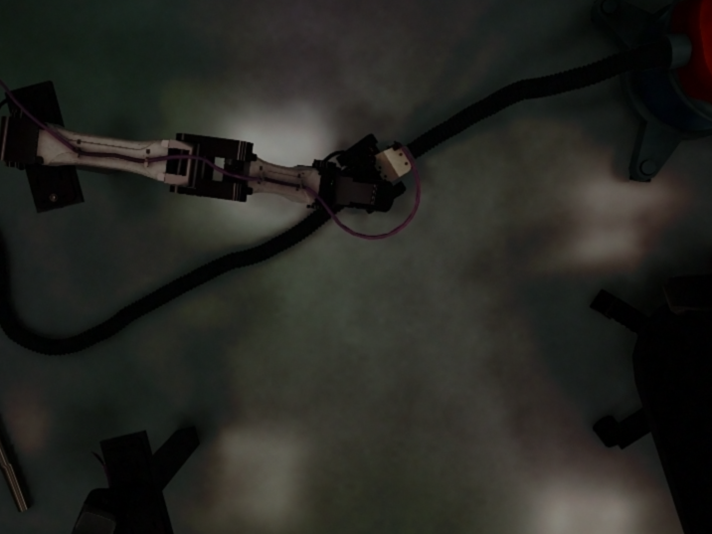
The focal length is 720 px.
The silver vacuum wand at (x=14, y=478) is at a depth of 1.57 m.
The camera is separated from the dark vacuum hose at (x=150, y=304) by 1.53 m.
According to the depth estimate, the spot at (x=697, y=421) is 1.08 m from the camera.
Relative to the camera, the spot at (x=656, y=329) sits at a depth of 1.08 m.
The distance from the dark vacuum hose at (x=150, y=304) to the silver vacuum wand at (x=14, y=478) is 0.49 m.
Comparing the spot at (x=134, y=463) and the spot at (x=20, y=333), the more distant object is the spot at (x=20, y=333).
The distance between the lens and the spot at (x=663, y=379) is 1.08 m.
